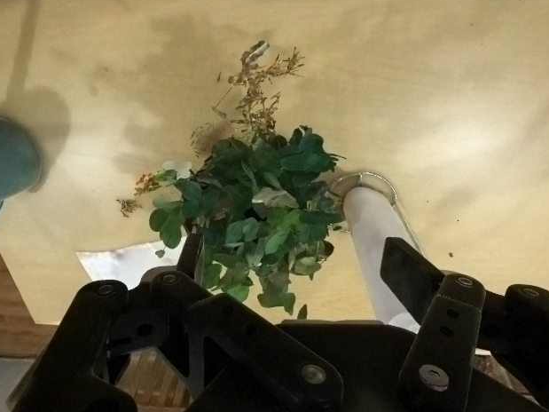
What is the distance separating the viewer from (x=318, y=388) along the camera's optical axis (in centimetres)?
6.7

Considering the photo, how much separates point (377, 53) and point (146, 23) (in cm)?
34.1

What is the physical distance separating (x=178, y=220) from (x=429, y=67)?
0.43 metres

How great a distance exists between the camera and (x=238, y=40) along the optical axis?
478mm

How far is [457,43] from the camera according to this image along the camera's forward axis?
473 mm

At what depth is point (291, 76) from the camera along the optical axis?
50.2 centimetres

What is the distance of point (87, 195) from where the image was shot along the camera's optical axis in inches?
24.69

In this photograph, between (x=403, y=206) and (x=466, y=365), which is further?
(x=403, y=206)

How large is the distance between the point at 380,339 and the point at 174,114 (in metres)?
0.52

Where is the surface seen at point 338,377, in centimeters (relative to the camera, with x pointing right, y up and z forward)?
(1.3, -3.5, 7.0)

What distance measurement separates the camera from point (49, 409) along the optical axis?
0.199ft

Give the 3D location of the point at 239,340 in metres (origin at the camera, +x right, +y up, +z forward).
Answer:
(-0.008, -0.031, 0.077)

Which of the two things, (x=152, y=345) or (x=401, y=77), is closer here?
(x=152, y=345)

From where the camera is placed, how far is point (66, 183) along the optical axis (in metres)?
0.61

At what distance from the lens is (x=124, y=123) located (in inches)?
21.63

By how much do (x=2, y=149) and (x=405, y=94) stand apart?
0.65 m

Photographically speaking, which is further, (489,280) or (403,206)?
(489,280)
